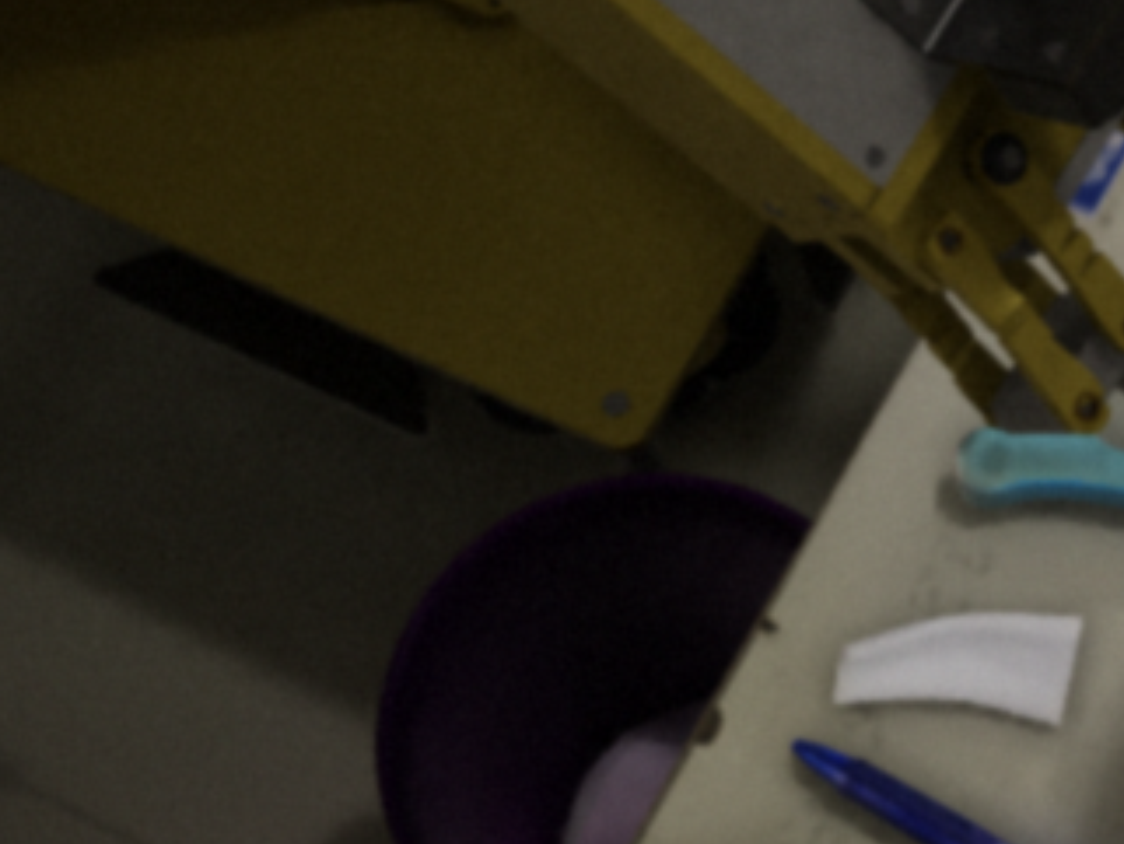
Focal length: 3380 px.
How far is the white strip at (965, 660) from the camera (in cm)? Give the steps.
Actual size ~ 6.3 cm
Edge pixels: (840, 648), (1070, 671)
Apparent size = sqrt((1070 - 840)**2 + (671 - 648)**2) = 231 px
Depth = focal length * actual size / apparent size = 3380 * 6.3 / 231 = 92.2 cm
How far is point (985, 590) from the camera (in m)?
0.93
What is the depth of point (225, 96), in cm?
159.9
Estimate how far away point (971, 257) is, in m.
0.65
